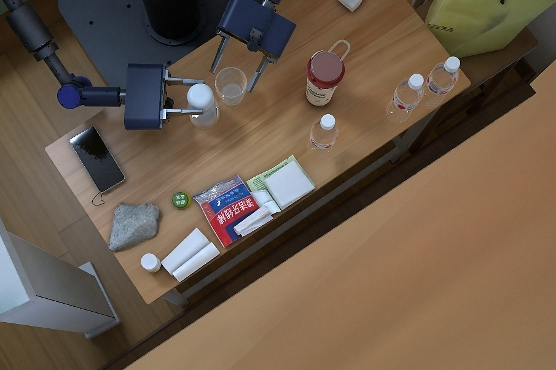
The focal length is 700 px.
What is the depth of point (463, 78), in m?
1.76
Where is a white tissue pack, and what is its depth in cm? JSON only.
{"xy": [298, 185], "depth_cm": 169.1}
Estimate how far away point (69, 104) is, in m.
1.66
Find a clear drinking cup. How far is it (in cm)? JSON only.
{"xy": [234, 91], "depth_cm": 175.9}
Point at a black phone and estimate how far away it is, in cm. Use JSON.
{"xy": [90, 142], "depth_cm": 174.4}
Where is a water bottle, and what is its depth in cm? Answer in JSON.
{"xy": [322, 142], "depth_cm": 158.9}
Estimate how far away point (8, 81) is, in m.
2.57
